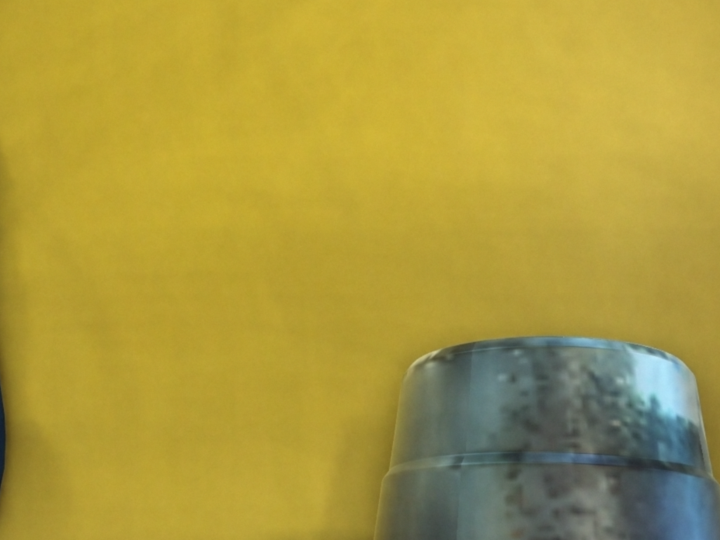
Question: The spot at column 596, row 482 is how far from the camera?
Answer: 12.2 cm

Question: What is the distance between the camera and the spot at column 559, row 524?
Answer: 12.0 cm

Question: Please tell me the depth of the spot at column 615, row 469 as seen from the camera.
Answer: 12.3 cm

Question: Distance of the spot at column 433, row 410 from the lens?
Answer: 13.7 cm

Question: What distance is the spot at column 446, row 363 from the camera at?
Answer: 13.9 cm

